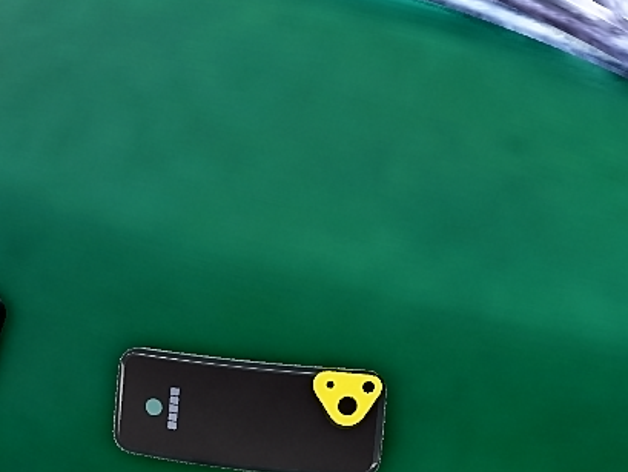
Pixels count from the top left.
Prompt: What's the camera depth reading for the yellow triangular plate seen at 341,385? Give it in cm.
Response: 20cm

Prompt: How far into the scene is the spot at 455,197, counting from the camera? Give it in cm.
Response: 23cm

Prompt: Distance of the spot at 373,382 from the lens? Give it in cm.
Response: 20cm

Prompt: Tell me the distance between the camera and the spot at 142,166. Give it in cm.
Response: 23cm

